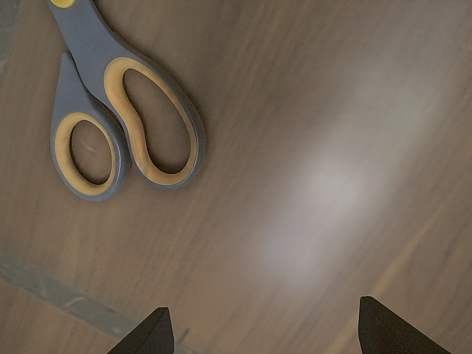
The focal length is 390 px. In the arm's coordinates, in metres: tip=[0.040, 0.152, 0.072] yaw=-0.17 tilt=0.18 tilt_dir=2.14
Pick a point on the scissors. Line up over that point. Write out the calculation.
Scissors: at (106, 51)
Going straight down, the gripper lands at: (283, 198)
Offset right in the picture ≈ -0.082 m
Offset up in the picture ≈ 0.080 m
Picture right, in the arm's axes = (cos(yaw), sin(yaw)) = (cos(-0.17), sin(-0.17)) = (0.986, -0.169)
Picture up, in the arm's axes = (-sin(yaw), cos(yaw)) = (0.169, 0.986)
Move = offset right × picture right + offset up × picture up = -0.082 × (0.986, -0.169) + 0.080 × (0.169, 0.986) = (-0.067, 0.093) m
New position = tip + move = (0.040, 0.152) + (-0.067, 0.093) = (-0.027, 0.245) m
Distance to move = √((-0.067)² + 0.093²) = 0.115 m
Lined up already (within 0.02 m)? 0.115 ≥ 0.02, so no
